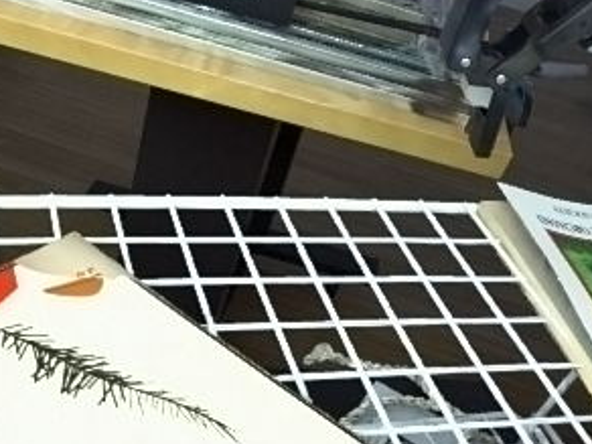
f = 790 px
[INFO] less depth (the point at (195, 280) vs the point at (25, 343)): The point at (25, 343).
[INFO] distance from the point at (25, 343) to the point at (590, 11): 27 cm.
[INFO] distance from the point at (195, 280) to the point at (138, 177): 67 cm.
